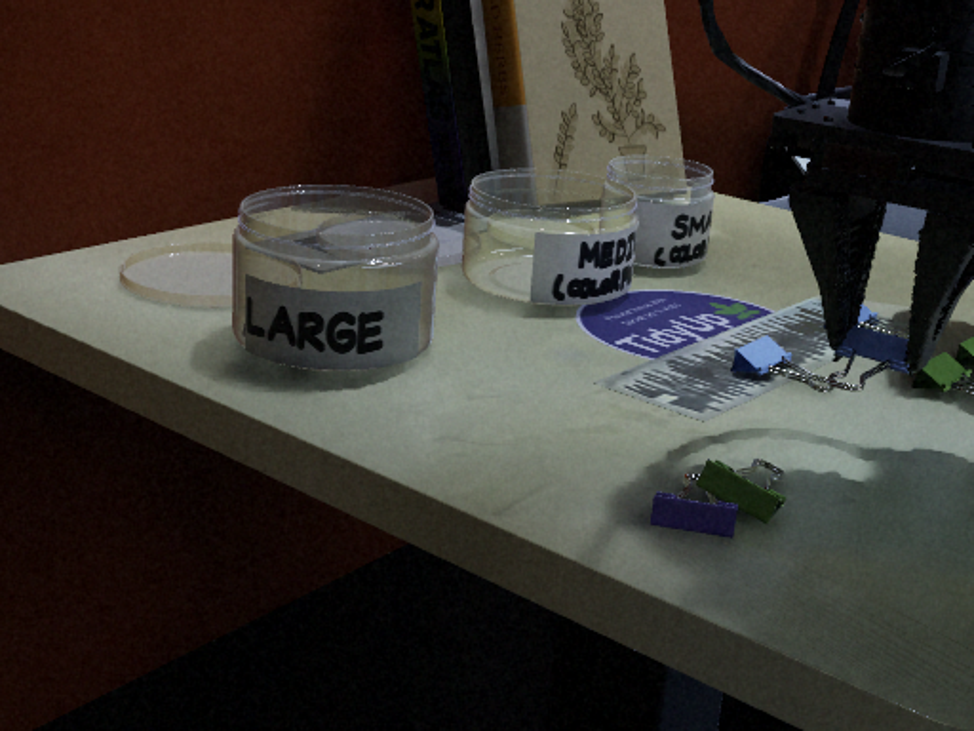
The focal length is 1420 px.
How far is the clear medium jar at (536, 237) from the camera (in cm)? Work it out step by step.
Physical size: about 9.9 cm
Opposite edges: (464, 237), (637, 237)
Apparent size = 637 - 464 = 173 px
Distance = focal length * physical size / apparent size = 1420 * 9.9 / 173 = 81.3 cm
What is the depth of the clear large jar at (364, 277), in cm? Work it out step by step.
Physical size: about 9.9 cm
Opposite edges: (232, 277), (437, 277)
Apparent size = 437 - 232 = 205 px
Distance = focal length * physical size / apparent size = 1420 * 9.9 / 205 = 68.6 cm
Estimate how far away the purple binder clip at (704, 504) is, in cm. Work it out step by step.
Physical size: about 3.2 cm
Opposite edges: (654, 496), (737, 510)
Apparent size = sqrt((737 - 654)^2 + (510 - 496)^2) = 84 px
Distance = focal length * physical size / apparent size = 1420 * 3.2 / 84 = 54.1 cm
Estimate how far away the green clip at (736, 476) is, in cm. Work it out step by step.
Physical size: about 3.4 cm
Opposite edges: (707, 460), (784, 502)
Apparent size = sqrt((784 - 707)^2 + (502 - 460)^2) = 88 px
Distance = focal length * physical size / apparent size = 1420 * 3.4 / 88 = 54.9 cm
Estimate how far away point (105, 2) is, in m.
0.806
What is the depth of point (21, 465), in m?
0.849
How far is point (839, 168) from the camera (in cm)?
55.5
